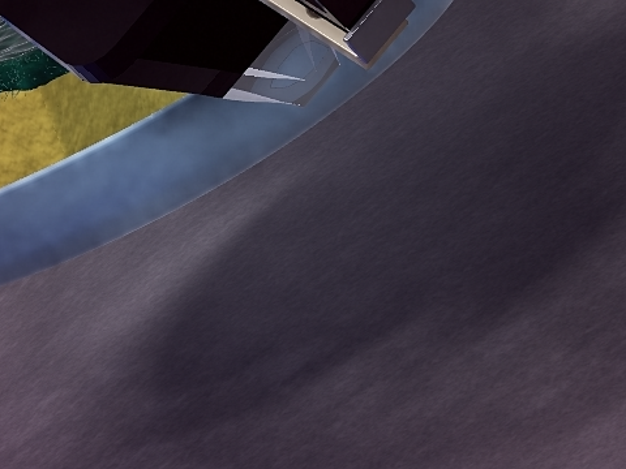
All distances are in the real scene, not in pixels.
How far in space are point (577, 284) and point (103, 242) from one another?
110 millimetres

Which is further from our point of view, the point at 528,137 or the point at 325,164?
the point at 325,164

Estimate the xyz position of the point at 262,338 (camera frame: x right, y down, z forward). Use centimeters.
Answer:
(-1.1, 2.3, 60.9)

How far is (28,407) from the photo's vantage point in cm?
64.3

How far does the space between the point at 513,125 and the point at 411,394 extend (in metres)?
0.112

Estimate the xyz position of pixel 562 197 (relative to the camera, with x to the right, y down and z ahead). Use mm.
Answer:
(54, -8, 592)

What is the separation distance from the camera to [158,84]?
1.426 ft

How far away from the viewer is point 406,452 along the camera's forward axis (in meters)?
0.527

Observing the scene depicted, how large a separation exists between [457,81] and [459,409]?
0.553 ft

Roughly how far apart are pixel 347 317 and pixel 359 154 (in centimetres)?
8.8

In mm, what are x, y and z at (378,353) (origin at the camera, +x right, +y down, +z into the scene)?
(14, 25, 571)

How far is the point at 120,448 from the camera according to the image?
0.596 metres

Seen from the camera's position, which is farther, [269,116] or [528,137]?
[528,137]

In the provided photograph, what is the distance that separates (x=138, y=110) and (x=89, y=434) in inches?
4.38

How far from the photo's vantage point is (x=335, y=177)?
0.669 m

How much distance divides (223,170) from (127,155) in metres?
0.022

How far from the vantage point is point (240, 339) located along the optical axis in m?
0.614

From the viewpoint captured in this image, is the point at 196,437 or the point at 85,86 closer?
the point at 85,86

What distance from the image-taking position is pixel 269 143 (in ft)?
1.605

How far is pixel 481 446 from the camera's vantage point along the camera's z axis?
20.25 inches

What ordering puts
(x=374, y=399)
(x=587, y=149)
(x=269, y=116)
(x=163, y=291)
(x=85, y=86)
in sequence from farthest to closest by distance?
1. (x=163, y=291)
2. (x=587, y=149)
3. (x=374, y=399)
4. (x=85, y=86)
5. (x=269, y=116)

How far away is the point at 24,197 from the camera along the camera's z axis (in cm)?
47.2

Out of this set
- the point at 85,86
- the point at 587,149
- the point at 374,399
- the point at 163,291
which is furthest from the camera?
the point at 163,291
